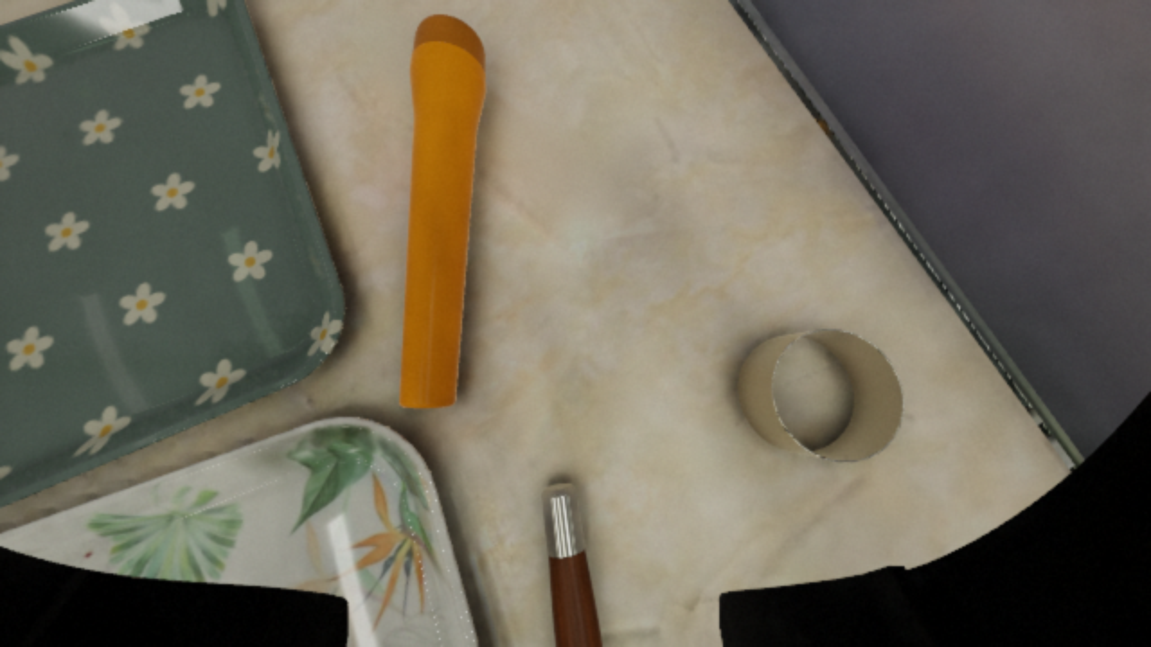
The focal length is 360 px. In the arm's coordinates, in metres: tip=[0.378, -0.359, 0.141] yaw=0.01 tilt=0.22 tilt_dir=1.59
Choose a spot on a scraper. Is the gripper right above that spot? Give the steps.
Scraper: pixel (572, 567)
Spot straight below the gripper: (558, 474)
Gap right in the image ≈ 0.009 m
Gap up in the image ≈ -0.040 m
Image right, in the arm's axes = (cos(yaw), sin(yaw)) = (cos(0.01), sin(0.01)) = (1.000, 0.010)
Image up, in the arm's axes = (-sin(yaw), cos(yaw)) = (-0.010, 1.000)
Move = gap right · image right + gap up · image up = 0.009 · (1.000, 0.010) + (-0.040) · (-0.010, 1.000) = (0.009, -0.040) m
Target = tip + move = (0.378, -0.359) + (0.009, -0.040) = (0.387, -0.399) m
Length of the move = √(0.009² + (-0.040)²) = 0.041 m
Lined up (within 0.02 m)? 0.041 ≥ 0.02, so no
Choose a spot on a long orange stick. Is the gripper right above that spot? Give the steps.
Long orange stick: pixel (436, 356)
Spot straight below the gripper: (558, 474)
Gap right in the image ≈ -0.064 m
Gap up in the image ≈ 0.067 m
Image right, in the arm's axes = (cos(yaw), sin(yaw)) = (cos(0.01), sin(0.01)) = (1.000, 0.010)
Image up, in the arm's axes = (-sin(yaw), cos(yaw)) = (-0.010, 1.000)
Move = gap right · image right + gap up · image up = -0.064 · (1.000, 0.010) + 0.067 · (-0.010, 1.000) = (-0.065, 0.066) m
Target = tip + move = (0.378, -0.359) + (-0.065, 0.066) = (0.313, -0.293) m
Length of the move = √((-0.065)² + 0.066²) = 0.093 m
Lined up (within 0.02 m)? 0.093 ≥ 0.02, so no
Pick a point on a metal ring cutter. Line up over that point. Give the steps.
Metal ring cutter: pixel (869, 399)
Spot straight below the gripper: (558, 474)
Gap right in the image ≈ 0.176 m
Gap up in the image ≈ 0.042 m
Image right, in the arm's axes = (cos(yaw), sin(yaw)) = (cos(0.01), sin(0.01)) = (1.000, 0.010)
Image up, in the arm's axes = (-sin(yaw), cos(yaw)) = (-0.010, 1.000)
Move = gap right · image right + gap up · image up = 0.176 · (1.000, 0.010) + 0.042 · (-0.010, 1.000) = (0.176, 0.044) m
Target = tip + move = (0.378, -0.359) + (0.176, 0.044) = (0.554, -0.315) m
Length of the move = √(0.176² + 0.044²) = 0.181 m
Lined up to begin with (within 0.02 m)? 0.181 ≥ 0.02, so no
